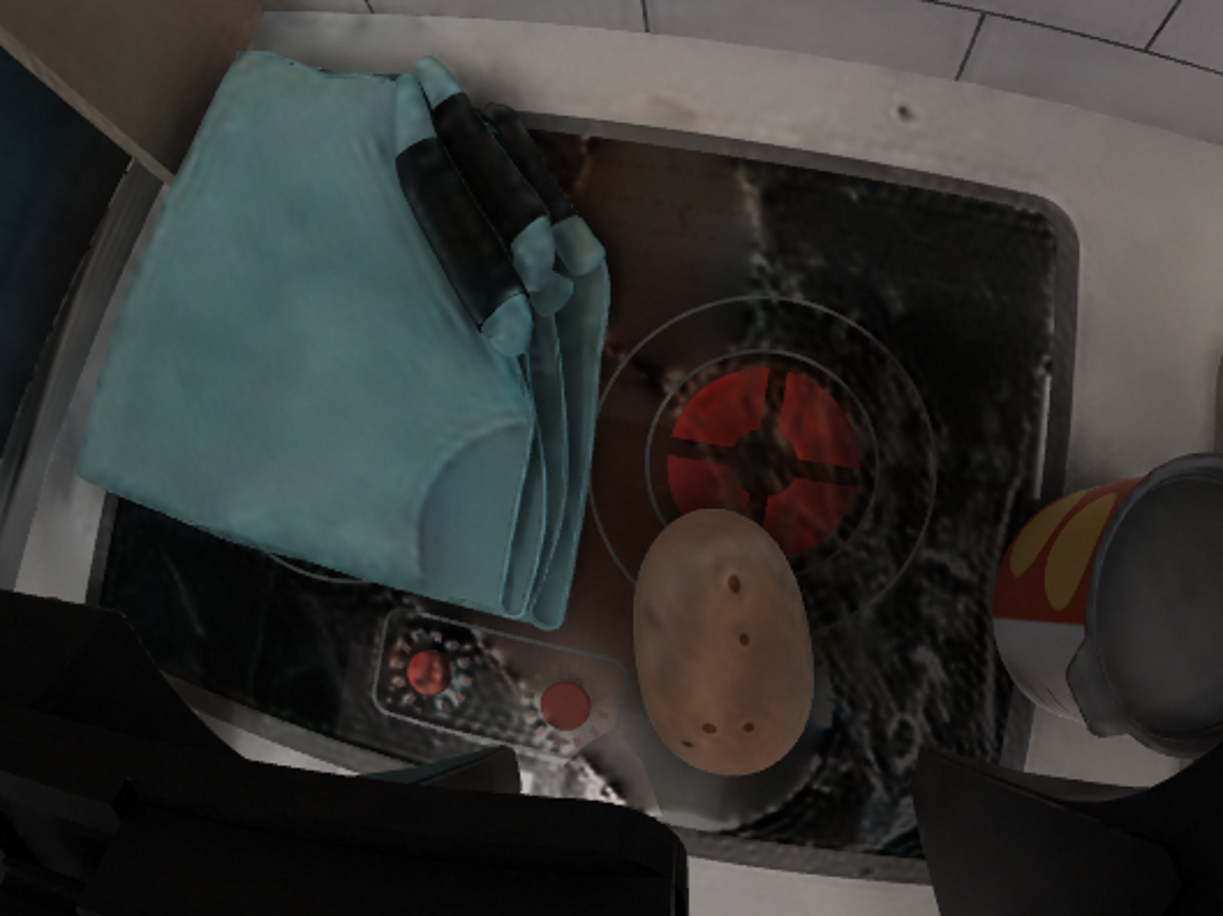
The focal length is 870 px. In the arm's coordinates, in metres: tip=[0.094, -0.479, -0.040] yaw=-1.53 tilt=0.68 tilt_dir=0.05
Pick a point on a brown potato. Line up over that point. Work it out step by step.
Brown potato: pixel (706, 597)
Where the gripper would land: (718, 745)
Gap right in the image ≈ -0.003 m
Gap up in the image ≈ 0.033 m
Image right, in the arm's axes = (cos(yaw), sin(yaw)) = (cos(-1.53), sin(-1.53)) = (0.041, -0.999)
Image up, in the arm's axes = (-sin(yaw), cos(yaw)) = (0.999, 0.041)
Move = gap right × image right + gap up × image up = -0.003 × (0.041, -0.999) + 0.033 × (0.999, 0.041) = (0.033, 0.004) m
Target = tip + move = (0.094, -0.479) + (0.033, 0.004) = (0.127, -0.475) m
Distance to move = √(0.033² + 0.004²) = 0.033 m
Lined up before moving (within 0.02 m)? 0.033 ≥ 0.02, so no
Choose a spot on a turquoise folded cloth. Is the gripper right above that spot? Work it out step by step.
Turquoise folded cloth: pixel (290, 359)
Where the gripper would land: (718, 745)
Gap right in the image ≈ -0.116 m
Gap up in the image ≈ 0.091 m
Image right, in the arm's axes = (cos(yaw), sin(yaw)) = (cos(-1.53), sin(-1.53)) = (0.041, -0.999)
Image up, in the arm's axes = (-sin(yaw), cos(yaw)) = (0.999, 0.041)
Move = gap right × image right + gap up × image up = -0.116 × (0.041, -0.999) + 0.091 × (0.999, 0.041) = (0.086, 0.120) m
Target = tip + move = (0.094, -0.479) + (0.086, 0.120) = (0.180, -0.359) m
Distance to move = √(0.086² + 0.120²) = 0.148 m
Lined up (within 0.02 m)? 0.148 ≥ 0.02, so no
